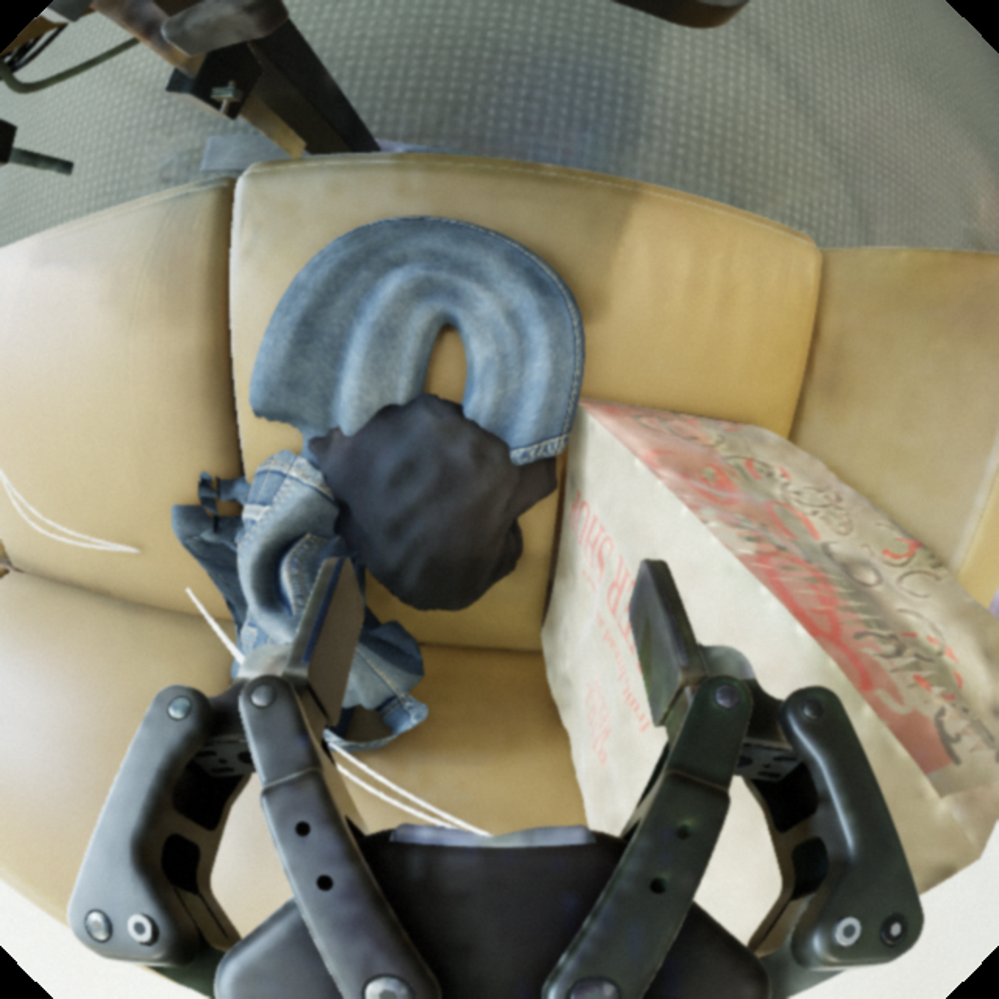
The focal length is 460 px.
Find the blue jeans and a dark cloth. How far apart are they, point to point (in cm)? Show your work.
Blue jeans: at (314, 375), depth ≈ 32.6 cm
Dark cloth: at (397, 506), depth ≈ 33.4 cm
Difference in the image plane ≈ 12.0 cm
Depth difference = 33.4 - 32.6 = 0.8 cm
Distance = sqrt(difference in the image plane^2 + depth difference^2) = sqrt(12.0^2 + 0.8^2) = 12.0 cm
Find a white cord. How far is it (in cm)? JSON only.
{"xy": [120, 547], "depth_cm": 41.4}
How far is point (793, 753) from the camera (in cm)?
6.7
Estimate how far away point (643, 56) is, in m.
0.552
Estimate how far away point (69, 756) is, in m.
0.274
